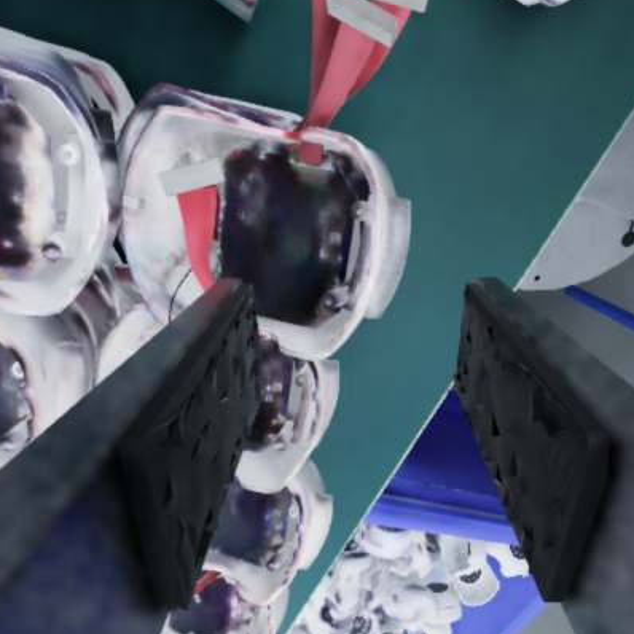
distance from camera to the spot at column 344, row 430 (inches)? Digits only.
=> 12.5
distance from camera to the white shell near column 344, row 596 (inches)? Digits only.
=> 23.4
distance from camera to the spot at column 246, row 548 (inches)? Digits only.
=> 9.1
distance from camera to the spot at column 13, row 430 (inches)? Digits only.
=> 6.8
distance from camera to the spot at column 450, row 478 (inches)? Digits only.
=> 25.5
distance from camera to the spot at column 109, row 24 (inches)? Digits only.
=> 8.4
